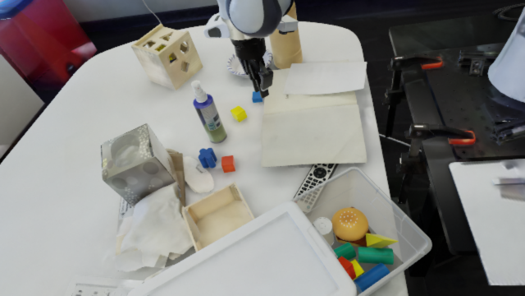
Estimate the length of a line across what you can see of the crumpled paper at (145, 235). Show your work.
Real span ≈ 15.9 cm
Edges: (120, 250), (188, 213)
Span in pixels = √((188 − 120)² + (250 − 213)²) = 77 px
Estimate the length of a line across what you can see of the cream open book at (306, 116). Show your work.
Real span ≈ 24.7 cm
Edges: (262, 118), (360, 114)
Span in pixels = √((360 − 262)² + (118 − 114)²) = 98 px
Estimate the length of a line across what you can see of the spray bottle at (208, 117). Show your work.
Real span ≈ 5.0 cm
Edges: (201, 121), (219, 113)
Span in pixels = √((219 − 201)² + (121 − 113)²) = 20 px
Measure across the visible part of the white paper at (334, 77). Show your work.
Real span ≈ 21.4 cm
Edges: (287, 79), (364, 77)
Span in pixels = √((364 − 287)² + (79 − 77)²) = 77 px
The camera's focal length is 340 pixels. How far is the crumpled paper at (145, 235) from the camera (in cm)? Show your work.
Distance from the camera = focal length × real span / span in pixels = 340 × 15.9 / 77 = 70.2 cm
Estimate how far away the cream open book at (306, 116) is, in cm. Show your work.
Distance from the camera = focal length × real span / span in pixels = 340 × 24.7 / 98 = 85.7 cm
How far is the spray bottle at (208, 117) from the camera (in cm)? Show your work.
Distance from the camera = focal length × real span / span in pixels = 340 × 5.0 / 20 = 85.0 cm
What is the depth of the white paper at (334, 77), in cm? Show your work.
Distance from the camera = focal length × real span / span in pixels = 340 × 21.4 / 77 = 94.5 cm
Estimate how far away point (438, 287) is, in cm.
126.7
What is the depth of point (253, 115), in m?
0.966
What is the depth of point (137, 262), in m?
0.681
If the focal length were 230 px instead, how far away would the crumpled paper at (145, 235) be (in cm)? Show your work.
Distance from the camera = focal length × real span / span in pixels = 230 × 15.9 / 77 = 47.5 cm
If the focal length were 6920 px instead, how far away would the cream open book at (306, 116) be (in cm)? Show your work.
Distance from the camera = focal length × real span / span in pixels = 6920 × 24.7 / 98 = 1744.1 cm
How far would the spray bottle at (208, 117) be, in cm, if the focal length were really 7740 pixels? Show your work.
Distance from the camera = focal length × real span / span in pixels = 7740 × 5.0 / 20 = 1935.0 cm
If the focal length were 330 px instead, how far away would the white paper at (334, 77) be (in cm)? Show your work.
Distance from the camera = focal length × real span / span in pixels = 330 × 21.4 / 77 = 91.7 cm
